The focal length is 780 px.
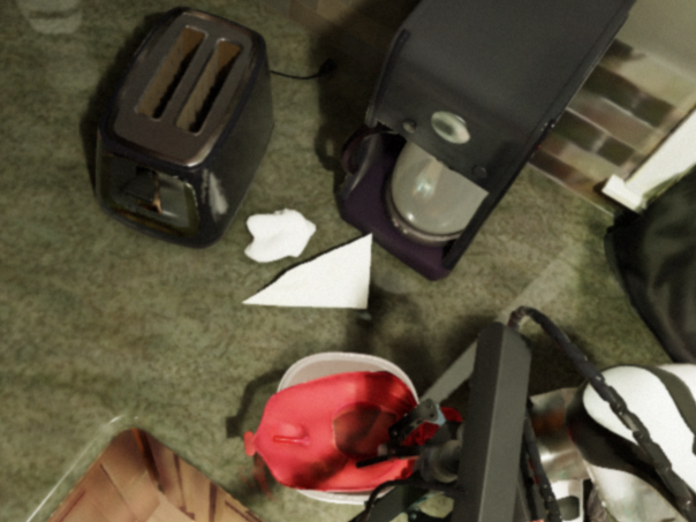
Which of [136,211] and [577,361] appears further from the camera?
[136,211]

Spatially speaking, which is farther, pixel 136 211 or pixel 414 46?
pixel 136 211

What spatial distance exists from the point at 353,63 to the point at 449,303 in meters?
0.41

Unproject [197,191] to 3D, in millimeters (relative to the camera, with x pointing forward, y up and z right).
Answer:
(927, 83, -181)

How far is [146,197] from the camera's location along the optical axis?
0.92m

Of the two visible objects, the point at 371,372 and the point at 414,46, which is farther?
the point at 371,372

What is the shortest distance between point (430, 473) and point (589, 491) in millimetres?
398

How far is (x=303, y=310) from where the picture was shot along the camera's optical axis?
1035 millimetres

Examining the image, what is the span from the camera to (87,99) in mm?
1114

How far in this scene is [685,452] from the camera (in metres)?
0.59

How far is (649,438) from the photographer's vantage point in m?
0.55

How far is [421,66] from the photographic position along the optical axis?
0.80 metres

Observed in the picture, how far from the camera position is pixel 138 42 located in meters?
1.17

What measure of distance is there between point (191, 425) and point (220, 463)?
5.7 cm

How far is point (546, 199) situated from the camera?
46.04 inches

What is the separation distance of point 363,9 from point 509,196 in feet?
1.13

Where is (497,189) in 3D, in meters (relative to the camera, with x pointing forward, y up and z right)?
(0.882, 0.080, 0.164)
